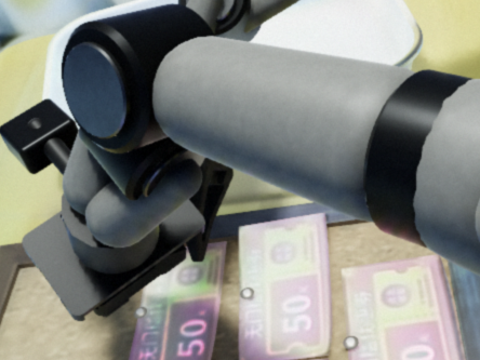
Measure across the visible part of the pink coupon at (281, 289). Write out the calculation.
Real size ≈ 7.1 cm
Edges: (238, 289), (330, 289)
Size in the image = 330 − 238 = 92 px
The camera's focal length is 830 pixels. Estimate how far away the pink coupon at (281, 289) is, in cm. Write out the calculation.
Distance = focal length × real size ÷ size in the image = 830 × 7.1 ÷ 92 = 64.1 cm
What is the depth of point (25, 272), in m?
0.70
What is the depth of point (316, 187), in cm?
31.4
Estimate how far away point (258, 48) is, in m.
0.35
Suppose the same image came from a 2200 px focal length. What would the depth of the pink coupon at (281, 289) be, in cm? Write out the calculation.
Distance = focal length × real size ÷ size in the image = 2200 × 7.1 ÷ 92 = 169.8 cm
